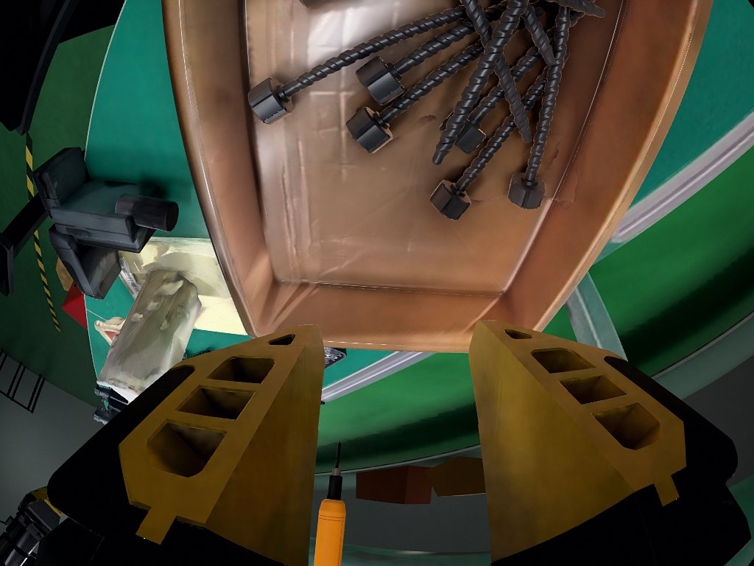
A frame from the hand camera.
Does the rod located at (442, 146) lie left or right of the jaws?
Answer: right
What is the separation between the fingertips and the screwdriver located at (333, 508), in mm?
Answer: 341 mm
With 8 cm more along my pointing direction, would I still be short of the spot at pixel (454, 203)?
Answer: yep
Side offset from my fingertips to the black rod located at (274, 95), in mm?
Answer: left by 62 mm
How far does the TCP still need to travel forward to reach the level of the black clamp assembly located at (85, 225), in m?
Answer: 0.108 m
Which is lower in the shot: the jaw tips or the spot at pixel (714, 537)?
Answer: the spot at pixel (714, 537)
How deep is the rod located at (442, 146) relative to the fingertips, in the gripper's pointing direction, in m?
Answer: 0.103 m
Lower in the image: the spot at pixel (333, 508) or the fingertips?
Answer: the spot at pixel (333, 508)
